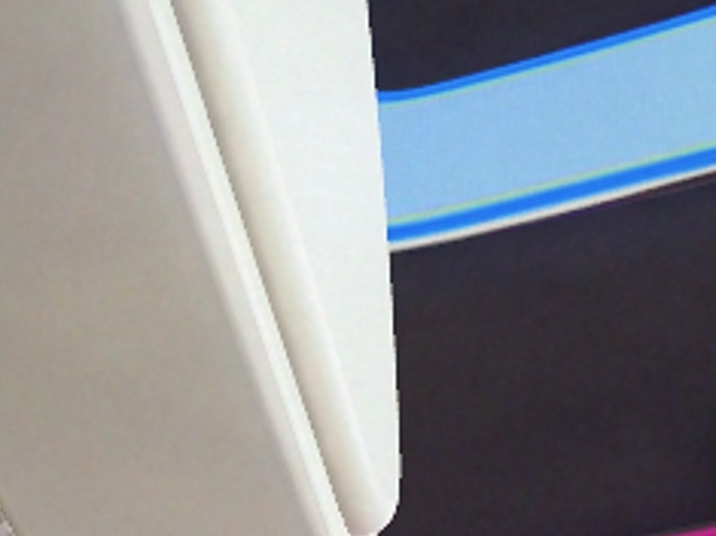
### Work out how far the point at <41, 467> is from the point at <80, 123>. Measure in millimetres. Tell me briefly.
approx 57 mm

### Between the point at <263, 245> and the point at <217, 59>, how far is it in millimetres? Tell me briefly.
Straight line: 27 mm.

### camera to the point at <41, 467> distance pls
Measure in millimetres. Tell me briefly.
220 mm from the camera.

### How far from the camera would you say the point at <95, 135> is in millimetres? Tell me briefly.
The camera is 183 mm from the point at <95, 135>.

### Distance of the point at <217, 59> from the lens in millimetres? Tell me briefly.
Around 189 mm.

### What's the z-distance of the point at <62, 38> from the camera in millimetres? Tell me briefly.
175 mm or so.

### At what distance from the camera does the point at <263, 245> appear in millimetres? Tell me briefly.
207 mm, roughly.

